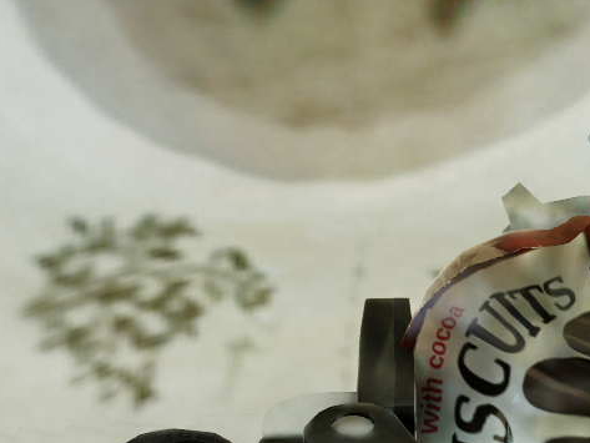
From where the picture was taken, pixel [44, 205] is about 0.228m away.
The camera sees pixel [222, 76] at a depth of 0.219m.
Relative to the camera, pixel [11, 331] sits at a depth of 0.235m.
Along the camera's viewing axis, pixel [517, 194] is 0.159m out.
